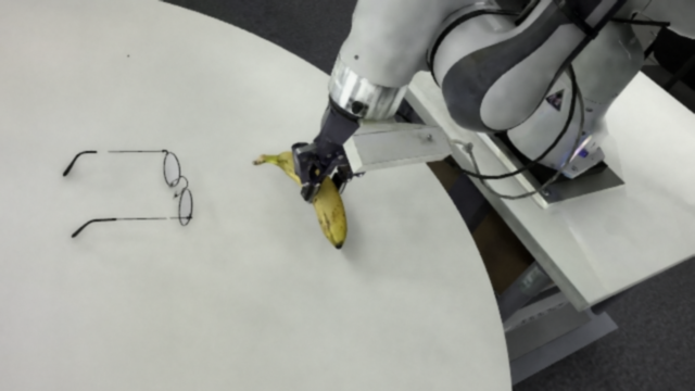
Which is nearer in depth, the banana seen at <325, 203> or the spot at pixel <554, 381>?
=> the banana seen at <325, 203>
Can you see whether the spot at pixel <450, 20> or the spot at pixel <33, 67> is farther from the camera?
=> the spot at pixel <33, 67>
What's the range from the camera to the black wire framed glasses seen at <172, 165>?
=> 65.7 centimeters
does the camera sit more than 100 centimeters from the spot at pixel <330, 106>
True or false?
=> false
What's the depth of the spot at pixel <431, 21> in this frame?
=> 47.4 centimeters
